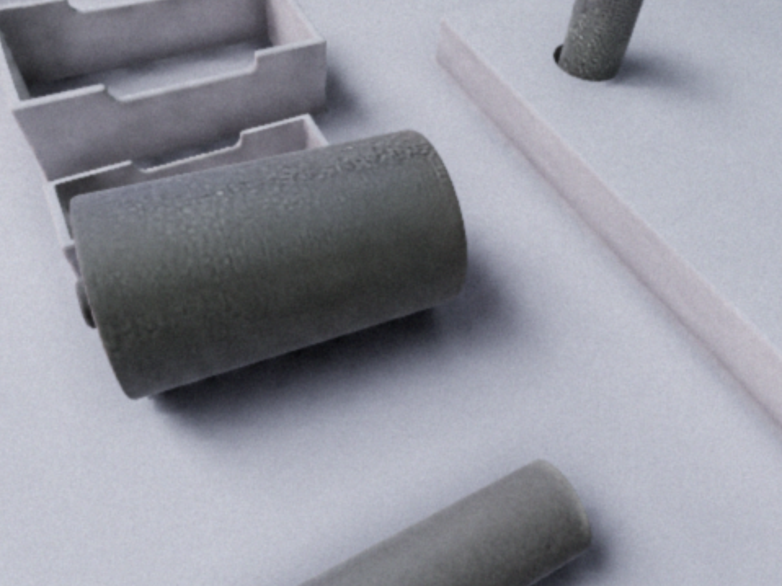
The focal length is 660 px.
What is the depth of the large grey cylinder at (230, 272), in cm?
9.7
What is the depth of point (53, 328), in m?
0.120
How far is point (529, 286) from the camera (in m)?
0.139
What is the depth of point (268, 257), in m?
0.099
